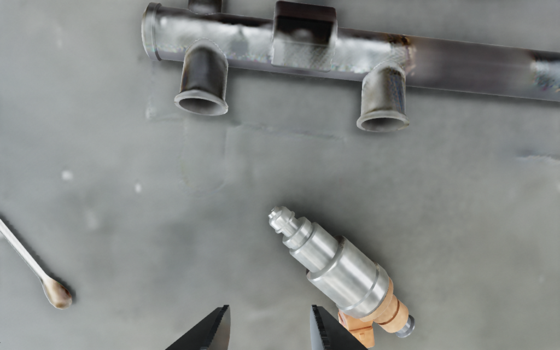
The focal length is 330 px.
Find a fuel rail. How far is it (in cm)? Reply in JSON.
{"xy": [381, 59], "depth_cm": 11.6}
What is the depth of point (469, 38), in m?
0.136
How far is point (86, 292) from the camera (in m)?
0.147
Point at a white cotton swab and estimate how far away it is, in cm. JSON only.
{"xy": [62, 294], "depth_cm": 14.1}
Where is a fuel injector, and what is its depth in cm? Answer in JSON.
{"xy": [361, 278], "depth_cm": 12.7}
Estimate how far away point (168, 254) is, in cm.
14.6
